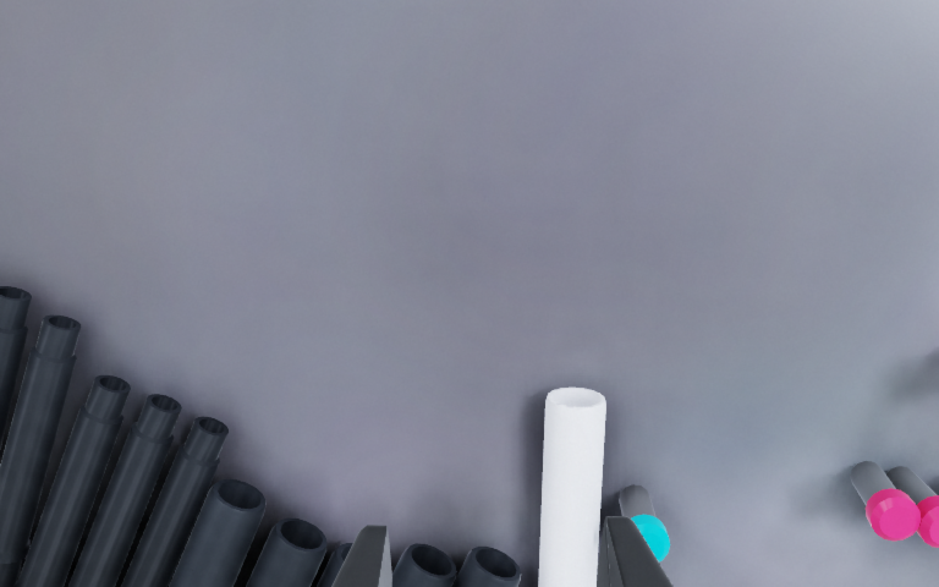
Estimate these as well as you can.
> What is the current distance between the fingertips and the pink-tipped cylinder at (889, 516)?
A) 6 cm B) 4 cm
A
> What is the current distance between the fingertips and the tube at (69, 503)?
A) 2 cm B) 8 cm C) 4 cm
B
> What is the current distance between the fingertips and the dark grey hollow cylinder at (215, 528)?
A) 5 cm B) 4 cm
A
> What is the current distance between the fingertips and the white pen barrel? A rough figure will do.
3 cm
